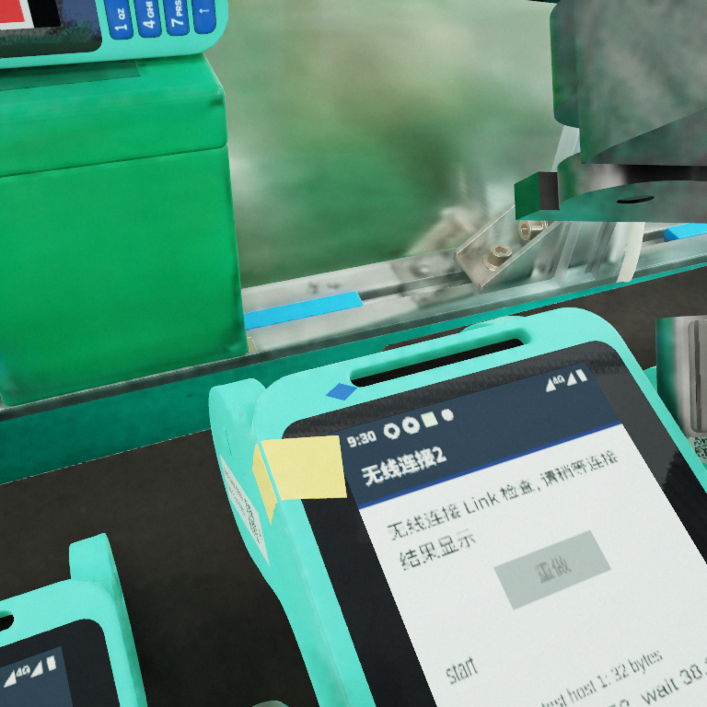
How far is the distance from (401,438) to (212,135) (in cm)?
14.2

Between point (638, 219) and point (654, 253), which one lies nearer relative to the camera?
point (638, 219)

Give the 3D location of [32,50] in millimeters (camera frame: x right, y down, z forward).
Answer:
(-95, -90, 212)

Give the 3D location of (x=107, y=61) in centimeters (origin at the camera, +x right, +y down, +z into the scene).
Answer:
(-7.7, -9.1, 22.2)

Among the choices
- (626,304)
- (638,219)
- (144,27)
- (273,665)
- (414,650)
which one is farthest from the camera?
(626,304)

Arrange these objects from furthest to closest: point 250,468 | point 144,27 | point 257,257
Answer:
1. point 257,257
2. point 144,27
3. point 250,468

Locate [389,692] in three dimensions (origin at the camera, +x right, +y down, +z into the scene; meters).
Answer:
(0.005, 0.046, 0.098)

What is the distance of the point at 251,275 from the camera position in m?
0.332

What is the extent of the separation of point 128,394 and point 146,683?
115mm

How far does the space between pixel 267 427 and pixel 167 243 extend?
145 millimetres

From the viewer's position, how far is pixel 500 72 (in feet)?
1.659

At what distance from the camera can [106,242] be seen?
234 millimetres

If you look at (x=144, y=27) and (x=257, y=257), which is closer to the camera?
(x=144, y=27)

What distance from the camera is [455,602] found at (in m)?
0.106

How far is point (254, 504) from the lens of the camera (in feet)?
0.434

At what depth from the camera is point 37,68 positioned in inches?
8.52

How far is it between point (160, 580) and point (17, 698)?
75mm

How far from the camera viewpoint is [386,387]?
0.404 ft

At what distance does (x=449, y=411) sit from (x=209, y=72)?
151 mm

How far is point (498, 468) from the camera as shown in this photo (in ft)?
0.391

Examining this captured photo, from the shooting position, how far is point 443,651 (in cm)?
10.2

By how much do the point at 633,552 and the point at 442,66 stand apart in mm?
458

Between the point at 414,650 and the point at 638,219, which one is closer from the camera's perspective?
the point at 638,219
